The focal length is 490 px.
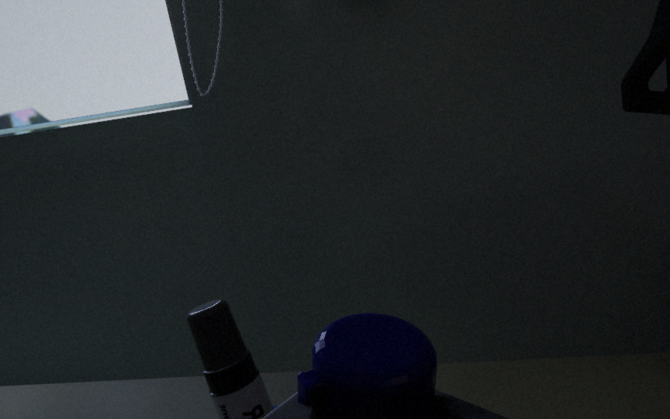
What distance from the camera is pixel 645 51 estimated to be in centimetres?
22.5

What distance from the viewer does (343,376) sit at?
0.222ft

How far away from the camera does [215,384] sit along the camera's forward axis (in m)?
0.141

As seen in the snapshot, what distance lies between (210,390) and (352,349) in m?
0.089

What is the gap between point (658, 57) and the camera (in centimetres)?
22.6

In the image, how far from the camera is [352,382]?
0.220ft

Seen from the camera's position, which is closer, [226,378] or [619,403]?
[226,378]

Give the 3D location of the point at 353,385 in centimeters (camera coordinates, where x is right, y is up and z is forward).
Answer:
(0.3, -2.4, 6.7)

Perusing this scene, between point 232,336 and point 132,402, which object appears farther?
point 132,402

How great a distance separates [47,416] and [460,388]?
0.285 m

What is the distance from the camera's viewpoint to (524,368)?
0.315 metres

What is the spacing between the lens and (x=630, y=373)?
0.297 m

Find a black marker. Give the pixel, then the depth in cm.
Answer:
(236, 409), 14.1 cm

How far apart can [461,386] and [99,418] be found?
0.243m

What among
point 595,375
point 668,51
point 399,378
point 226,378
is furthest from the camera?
point 595,375

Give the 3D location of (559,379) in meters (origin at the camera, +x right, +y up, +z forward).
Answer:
(0.137, -0.104, 0.300)

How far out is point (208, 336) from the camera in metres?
0.140
